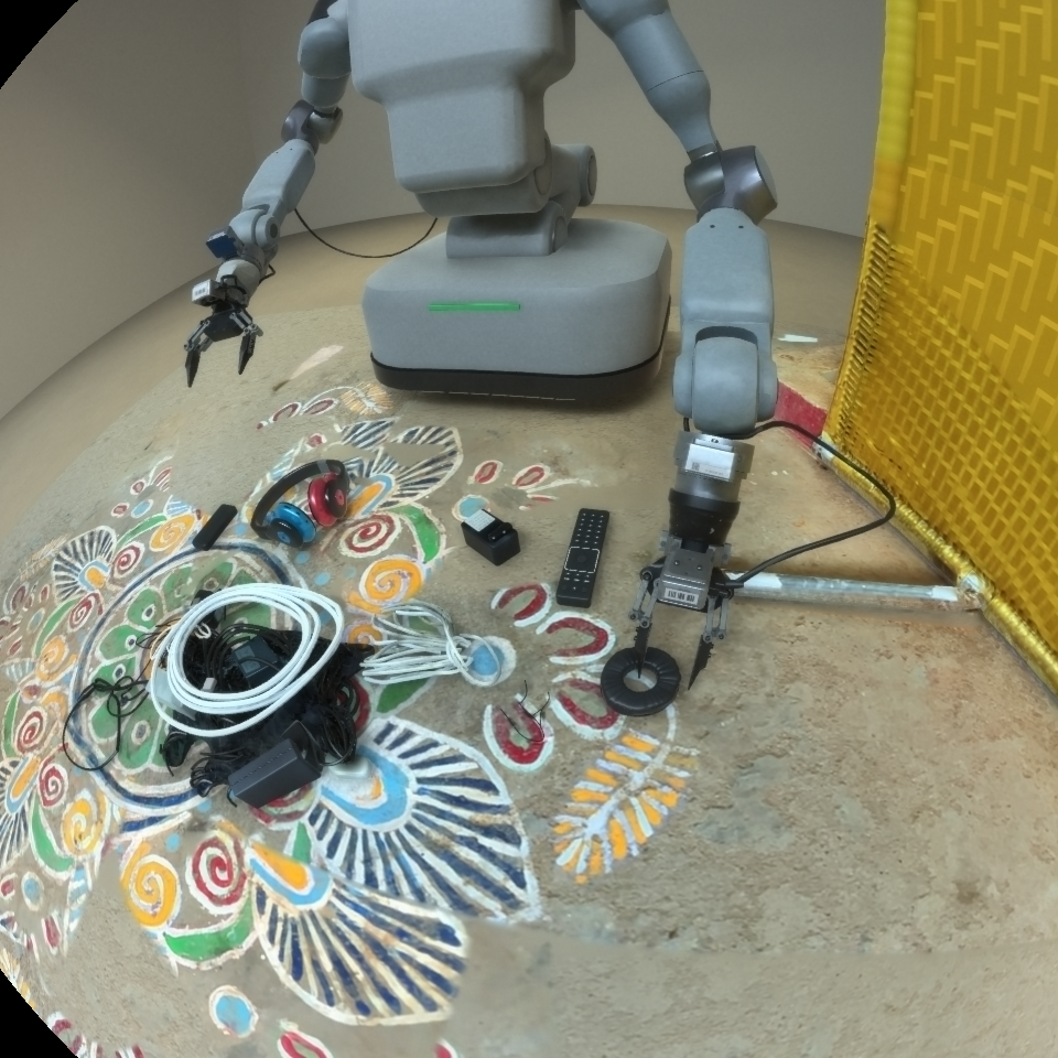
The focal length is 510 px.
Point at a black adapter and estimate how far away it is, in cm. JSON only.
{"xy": [492, 533], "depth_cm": 63.0}
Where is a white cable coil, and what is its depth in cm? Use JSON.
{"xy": [203, 705], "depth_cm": 40.4}
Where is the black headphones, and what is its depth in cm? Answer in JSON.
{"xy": [284, 519], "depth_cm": 63.3}
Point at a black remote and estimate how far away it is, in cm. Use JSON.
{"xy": [582, 593], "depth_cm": 59.7}
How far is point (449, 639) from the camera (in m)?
0.535
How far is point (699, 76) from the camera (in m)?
0.453
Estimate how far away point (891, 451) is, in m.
0.653
